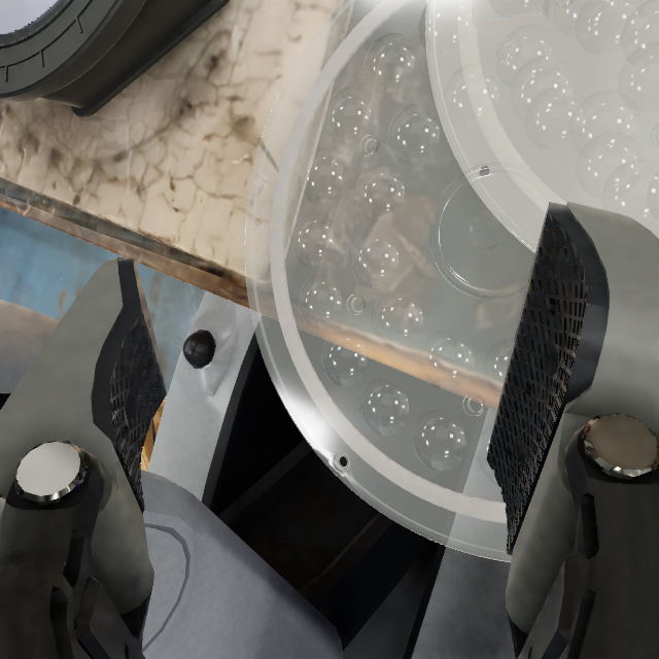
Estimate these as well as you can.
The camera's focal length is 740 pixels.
1. Which of the two, the point at (33,399) or the point at (306,485), is further from the camera?
the point at (306,485)
2. In this photo, does the point at (137,92) lie less than 9.1 in from the point the shot was taken from? Yes or no?
no
3. Is the point at (624,305) farther from the camera than the point at (145,413)? Yes or no?
no
4. Tell me which of the point at (512,590) and the point at (617,422) sits nearer to the lens.
the point at (617,422)
